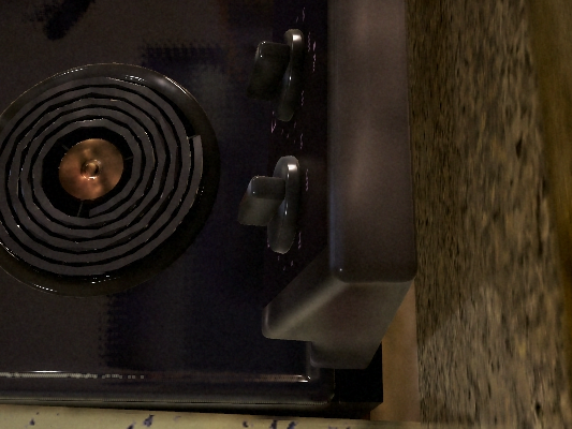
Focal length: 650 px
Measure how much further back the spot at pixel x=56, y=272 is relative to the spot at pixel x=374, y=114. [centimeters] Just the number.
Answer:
27.3
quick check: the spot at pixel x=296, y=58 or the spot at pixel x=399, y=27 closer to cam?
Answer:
spot at pixel x=399, y=27
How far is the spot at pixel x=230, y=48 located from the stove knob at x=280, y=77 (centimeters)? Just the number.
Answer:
28.7
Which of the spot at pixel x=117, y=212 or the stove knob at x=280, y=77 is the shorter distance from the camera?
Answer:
stove knob at x=280, y=77
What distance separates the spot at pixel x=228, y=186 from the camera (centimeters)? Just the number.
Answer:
56.1
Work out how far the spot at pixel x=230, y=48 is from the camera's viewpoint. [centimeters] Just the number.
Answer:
60.8
